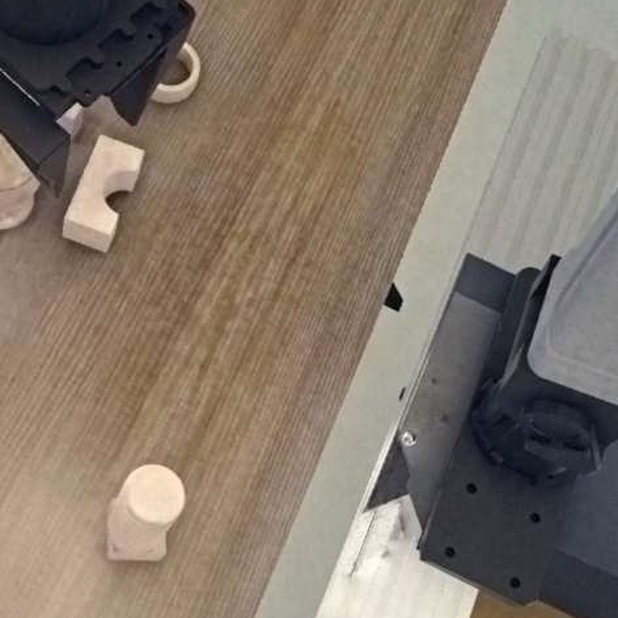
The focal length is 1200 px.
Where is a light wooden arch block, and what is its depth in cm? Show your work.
Pixel: (89, 228)
Endpoints: (82, 243), (123, 142)
Size in pixels = √((123 − 82)² + (243 − 142)²) = 109 px
Actual size ≈ 6.7 cm
Distance from the camera = focal length × actual size ÷ size in pixels = 1200 × 6.7 ÷ 109 = 73.8 cm
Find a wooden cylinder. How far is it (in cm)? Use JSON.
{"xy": [142, 515], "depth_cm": 56.1}
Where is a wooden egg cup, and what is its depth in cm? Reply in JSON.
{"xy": [12, 208], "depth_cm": 73.0}
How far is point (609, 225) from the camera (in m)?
0.481
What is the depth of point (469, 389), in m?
0.729
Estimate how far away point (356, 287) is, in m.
0.757
